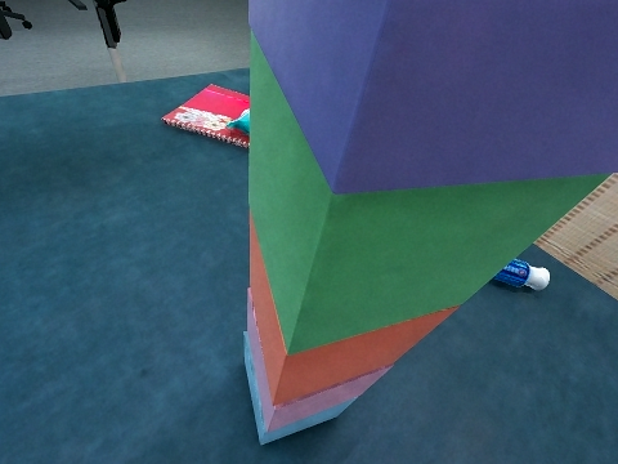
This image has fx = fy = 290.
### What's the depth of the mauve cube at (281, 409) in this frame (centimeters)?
14.1 centimetres

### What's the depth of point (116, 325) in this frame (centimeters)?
28.4 centimetres

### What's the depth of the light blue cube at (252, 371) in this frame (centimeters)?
21.2 centimetres

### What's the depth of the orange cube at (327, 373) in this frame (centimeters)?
12.5 centimetres

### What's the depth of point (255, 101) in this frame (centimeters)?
8.8 centimetres

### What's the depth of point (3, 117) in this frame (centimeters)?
46.1 centimetres

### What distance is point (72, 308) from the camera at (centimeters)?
28.8 centimetres

